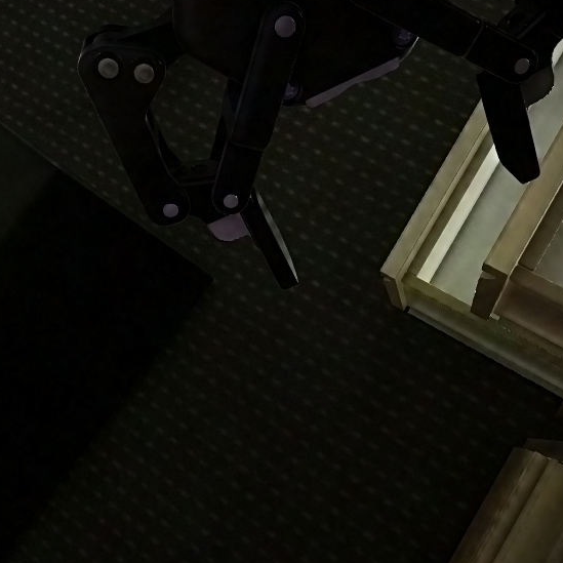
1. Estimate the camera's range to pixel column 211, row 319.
It's 100.9 centimeters away.
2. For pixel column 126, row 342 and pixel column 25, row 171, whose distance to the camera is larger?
Pixel column 126, row 342 lies farther out.
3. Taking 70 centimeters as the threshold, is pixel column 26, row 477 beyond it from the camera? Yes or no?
yes
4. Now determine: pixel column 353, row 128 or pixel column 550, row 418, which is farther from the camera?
The farther one is pixel column 353, row 128.
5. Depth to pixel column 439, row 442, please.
It's roughly 90.3 centimeters from the lens.
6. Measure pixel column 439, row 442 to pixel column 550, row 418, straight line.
About 14.7 centimeters apart.
